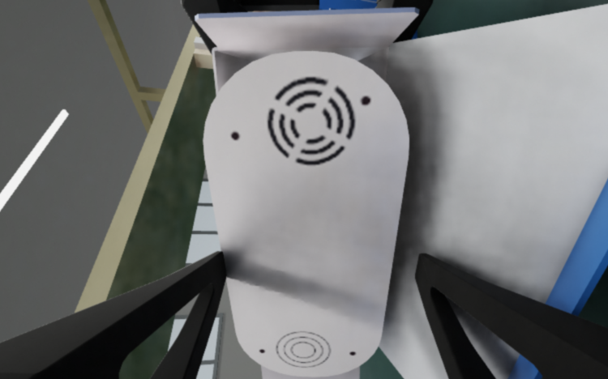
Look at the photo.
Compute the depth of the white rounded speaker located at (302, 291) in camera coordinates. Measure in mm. Close to 122 millimeters.
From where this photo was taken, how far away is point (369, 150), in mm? It's 94 millimeters away.
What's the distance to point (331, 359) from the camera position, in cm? 14.1 centimeters, roughly.
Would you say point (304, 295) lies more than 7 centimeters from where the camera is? Yep
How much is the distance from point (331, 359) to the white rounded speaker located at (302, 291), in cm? Around 5.3 centimeters, point to point.
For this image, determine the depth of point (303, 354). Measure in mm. Estimated at 140 millimeters.
